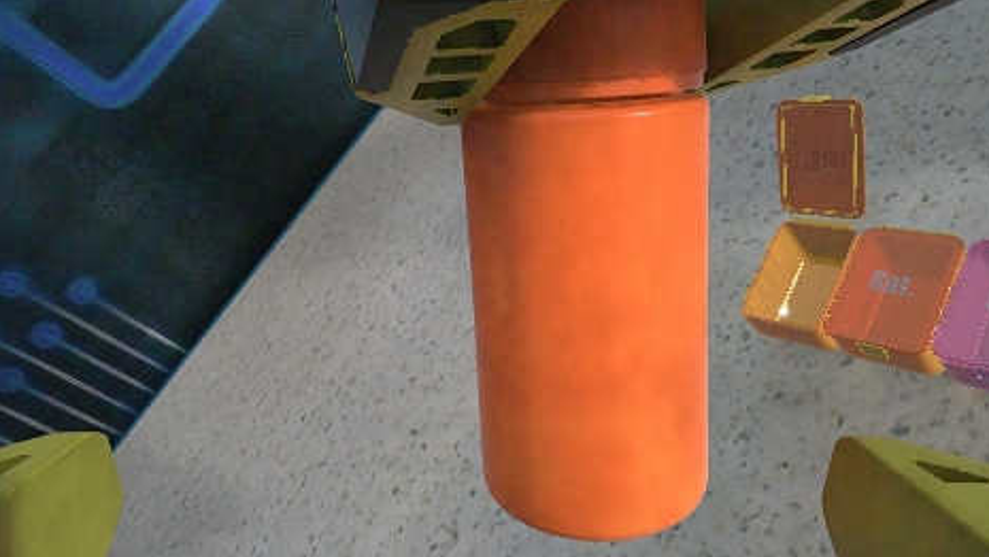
Input: Please estimate how far the orange cylindrical pill container at <596, 394> lies ahead of the gripper tips along its pointing axis. Reply in plain English.
Output: Roughly 3.9cm.
Input: Please estimate how far pixel <977, 392> lies ahead of the gripper tips along its pointing axis. Reply in plain English.
Output: Roughly 8.7cm.
Input: Please estimate how far pixel <283, 296> lies ahead of the gripper tips along its pointing axis. Reply in plain English.
Output: Roughly 34.6cm.
Input: Please estimate how far pixel <547, 39> lies ahead of the gripper tips along its pointing axis. Reply in plain English.
Output: Roughly 5.8cm.
